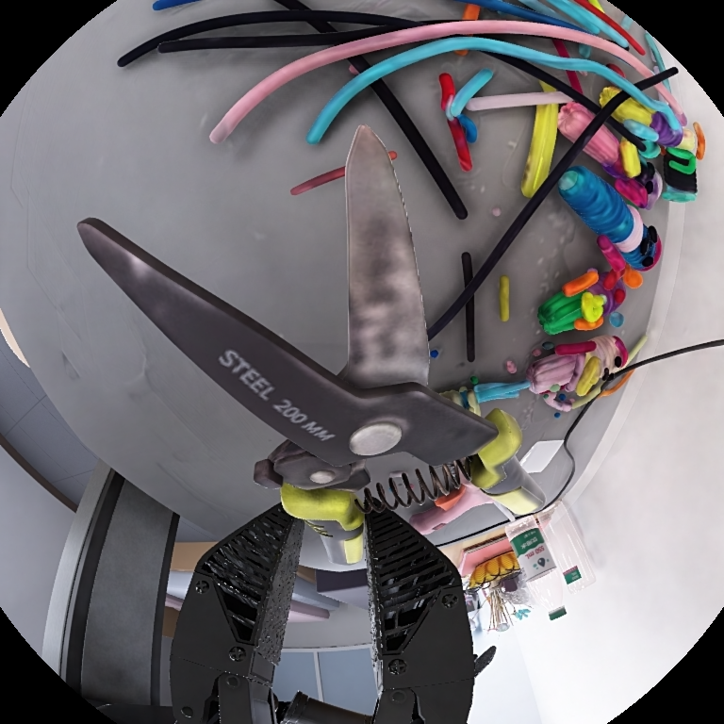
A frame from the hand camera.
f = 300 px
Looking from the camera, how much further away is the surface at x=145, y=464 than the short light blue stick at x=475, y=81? Roughly 12.9 centimetres.
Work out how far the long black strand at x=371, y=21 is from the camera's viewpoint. The depth is 6.8 centimetres.
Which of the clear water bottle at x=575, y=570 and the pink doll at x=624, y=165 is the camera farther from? I'd go with the clear water bottle.
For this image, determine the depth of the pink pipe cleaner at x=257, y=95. 8.1 centimetres, roughly.
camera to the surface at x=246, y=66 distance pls The depth is 8.0 centimetres.
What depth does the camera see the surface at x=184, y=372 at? It's about 17.0 centimetres away.
